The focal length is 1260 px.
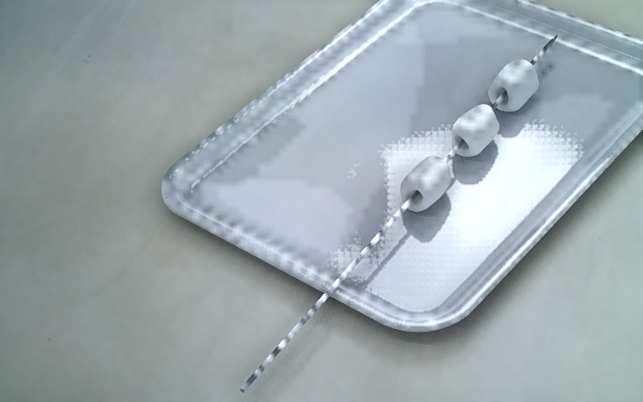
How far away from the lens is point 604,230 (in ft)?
2.067

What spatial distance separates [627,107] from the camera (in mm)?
693

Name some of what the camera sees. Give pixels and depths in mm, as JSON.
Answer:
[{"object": "metal skewer", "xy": [337, 284], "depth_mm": 599}]

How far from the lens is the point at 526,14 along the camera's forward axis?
2.487 ft

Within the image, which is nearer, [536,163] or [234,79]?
[536,163]

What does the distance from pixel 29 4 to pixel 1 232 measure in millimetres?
224

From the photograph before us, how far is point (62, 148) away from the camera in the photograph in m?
0.723

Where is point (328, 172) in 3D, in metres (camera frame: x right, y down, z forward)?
(0.004, -0.015, 0.674)

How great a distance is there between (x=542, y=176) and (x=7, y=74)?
342 mm

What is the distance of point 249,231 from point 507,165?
0.462 ft

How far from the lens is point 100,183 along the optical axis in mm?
696

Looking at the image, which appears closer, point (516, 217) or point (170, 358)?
point (170, 358)

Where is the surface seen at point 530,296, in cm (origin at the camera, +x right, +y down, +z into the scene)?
(10.0, 4.6, 60.2)

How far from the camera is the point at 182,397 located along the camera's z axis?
578 millimetres

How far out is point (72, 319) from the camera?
621 mm

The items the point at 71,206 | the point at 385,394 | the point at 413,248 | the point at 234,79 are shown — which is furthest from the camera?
the point at 234,79

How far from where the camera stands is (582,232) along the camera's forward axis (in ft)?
2.070

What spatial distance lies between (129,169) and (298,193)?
0.338 feet
